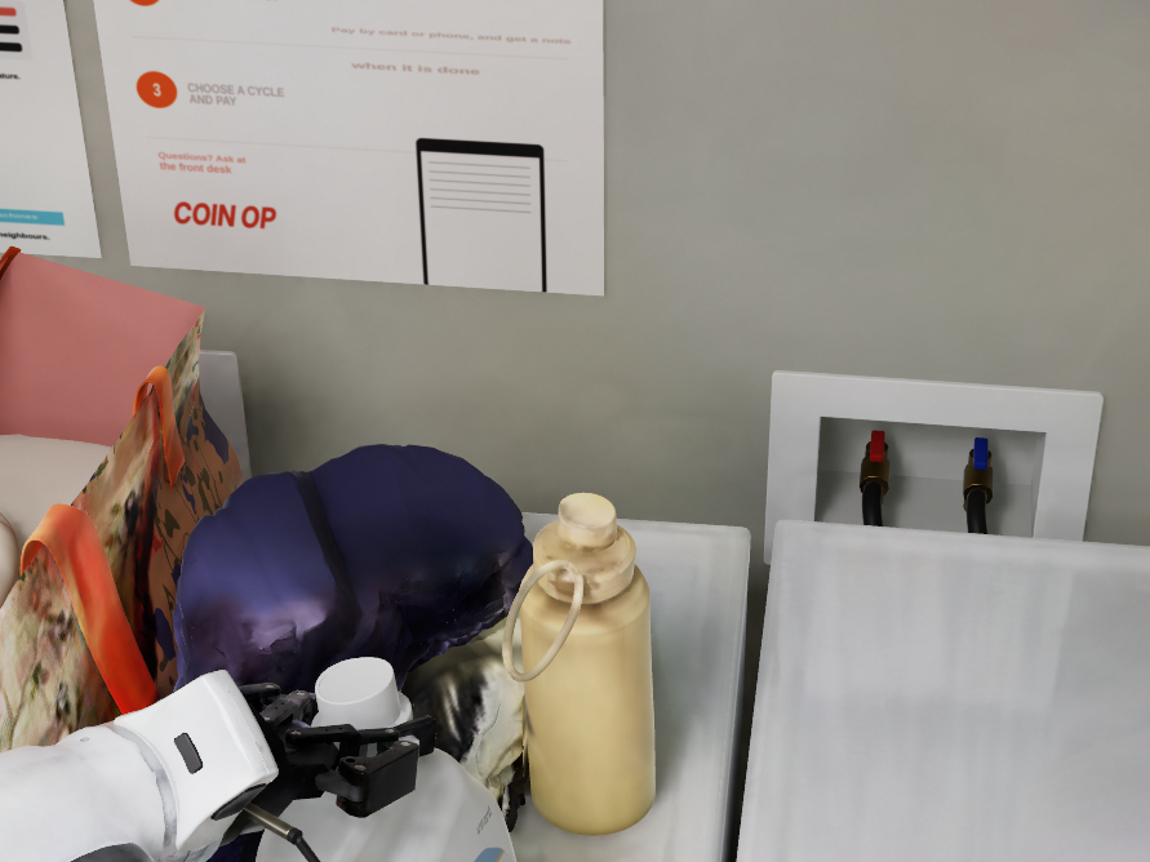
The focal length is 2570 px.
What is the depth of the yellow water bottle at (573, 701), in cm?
180.1
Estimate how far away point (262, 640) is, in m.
1.724
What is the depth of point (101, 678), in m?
1.725
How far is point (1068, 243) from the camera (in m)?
2.059
